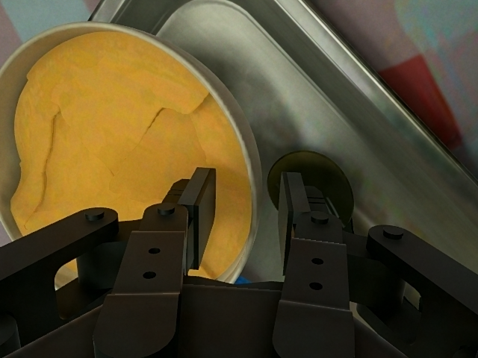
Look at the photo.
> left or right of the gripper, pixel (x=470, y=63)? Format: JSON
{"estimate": "right"}
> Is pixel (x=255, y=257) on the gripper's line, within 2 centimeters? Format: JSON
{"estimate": false}
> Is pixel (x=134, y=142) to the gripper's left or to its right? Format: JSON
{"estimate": "left"}
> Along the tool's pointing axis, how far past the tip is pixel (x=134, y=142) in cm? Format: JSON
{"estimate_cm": 0.8}
